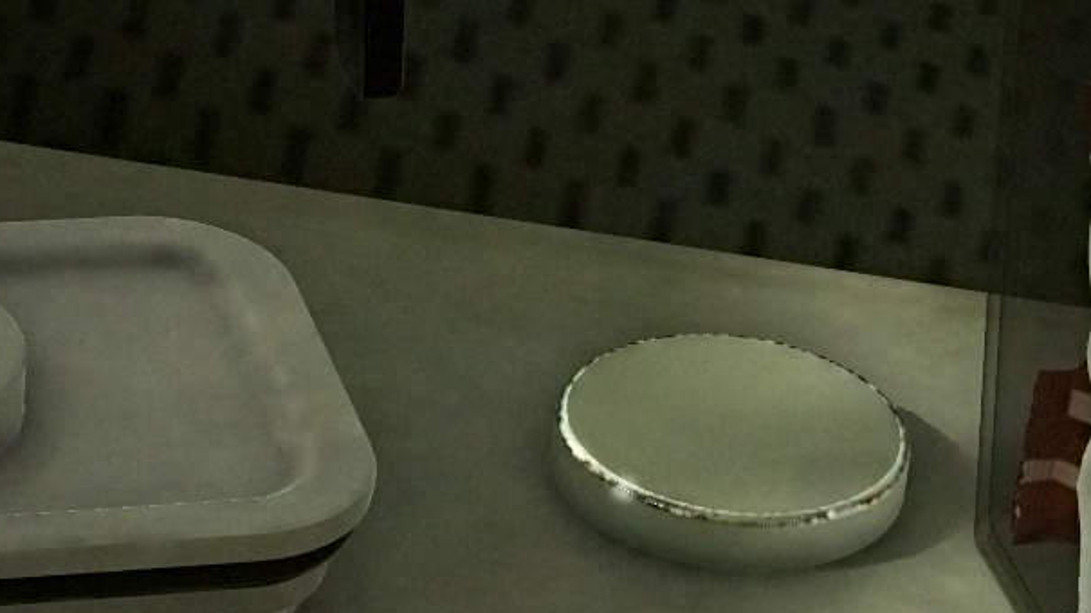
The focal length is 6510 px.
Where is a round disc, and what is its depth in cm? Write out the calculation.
Position in the image: (671, 458)
Edge pixels: (554, 427), (907, 477)
Span in the image = √((907 − 554)² + (477 − 427)²) = 357 px
Actual span ≈ 6.4 cm
Distance = focal length × actual span / span in the image = 6510 × 6.4 / 357 = 116.7 cm
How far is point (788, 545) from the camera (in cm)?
115.1
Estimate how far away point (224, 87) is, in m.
1.357
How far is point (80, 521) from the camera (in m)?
1.084
